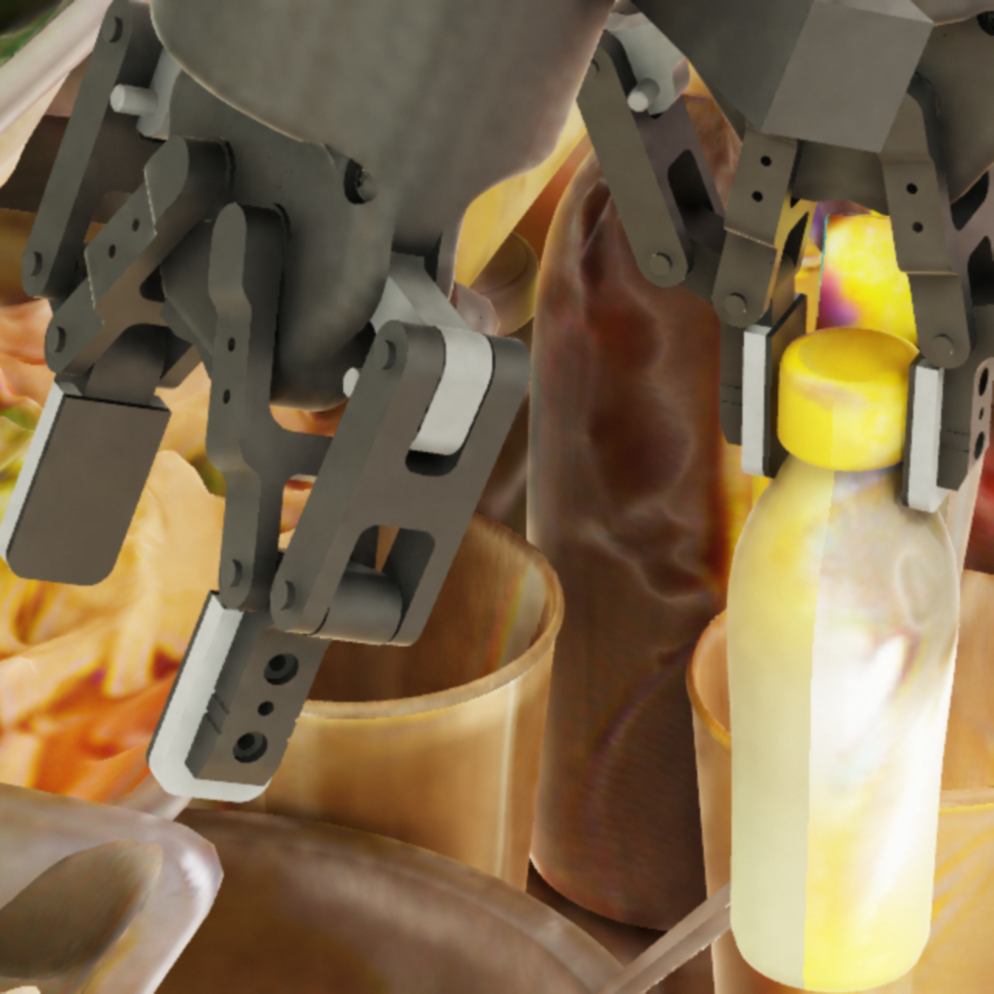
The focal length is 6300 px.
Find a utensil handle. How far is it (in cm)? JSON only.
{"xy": [676, 952], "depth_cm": 166.7}
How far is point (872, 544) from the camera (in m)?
1.387
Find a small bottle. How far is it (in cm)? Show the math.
Position in the image: (816, 760)
Edge pixels: (726, 602), (959, 602)
Apparent size = 959 - 726 = 233 px
Physical size ≈ 5.2 cm
Depth = focal length * physical size / apparent size = 6300 * 5.2 / 233 = 140.6 cm
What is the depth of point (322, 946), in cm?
175.8
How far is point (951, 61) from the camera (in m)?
1.331
